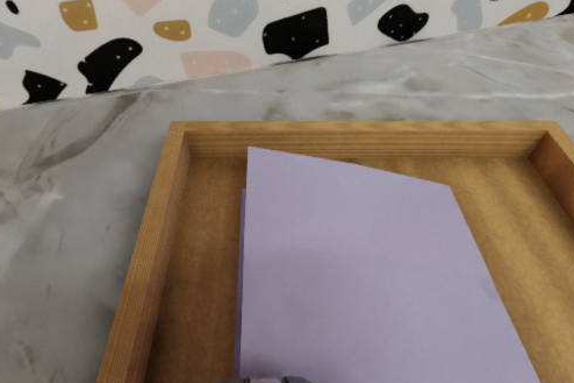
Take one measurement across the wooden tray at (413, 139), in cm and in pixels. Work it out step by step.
True span: about 17.3 cm
Edge pixels: (187, 140), (540, 139)
Span in the image = sqrt((540 - 187)^2 + (140 - 139)^2) = 353 px
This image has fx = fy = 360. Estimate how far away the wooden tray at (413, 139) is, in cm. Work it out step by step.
Distance = focal length * true span / span in the image = 360 * 17.3 / 353 = 17.6 cm
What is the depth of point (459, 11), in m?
0.327
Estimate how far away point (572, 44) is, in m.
0.280
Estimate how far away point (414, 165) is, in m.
0.182
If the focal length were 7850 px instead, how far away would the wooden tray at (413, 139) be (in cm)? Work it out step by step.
Distance = focal length * true span / span in the image = 7850 * 17.3 / 353 = 384.7 cm
